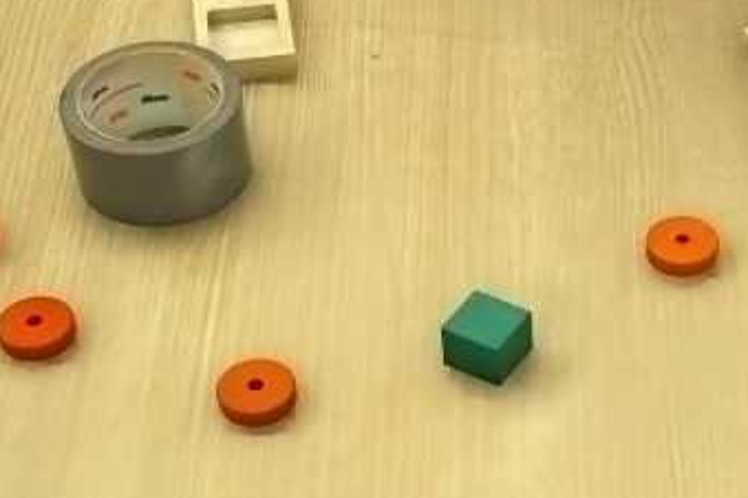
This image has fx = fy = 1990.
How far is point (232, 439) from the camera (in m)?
0.927
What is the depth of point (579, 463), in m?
0.918
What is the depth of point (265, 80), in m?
1.113
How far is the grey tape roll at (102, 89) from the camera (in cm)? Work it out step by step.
Physical size ≈ 9.1 cm
Edge pixels: (68, 151), (246, 116)
Size in pixels = sqrt((246 - 68)^2 + (151 - 116)^2) = 181 px
Distance = focal length * physical size / size in pixels = 1990 * 9.1 / 181 = 100.0 cm
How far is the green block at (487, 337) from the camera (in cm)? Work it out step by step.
Physical size ≈ 4.3 cm
Edge pixels: (447, 321), (527, 354)
Size in pixels = sqrt((527 - 447)^2 + (354 - 321)^2) = 87 px
Distance = focal length * physical size / size in pixels = 1990 * 4.3 / 87 = 98.4 cm
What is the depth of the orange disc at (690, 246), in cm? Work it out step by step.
Physical size ≈ 3.6 cm
Edge pixels: (647, 246), (718, 246)
Size in pixels = 718 - 647 = 71 px
Distance = focal length * physical size / size in pixels = 1990 * 3.6 / 71 = 100.9 cm
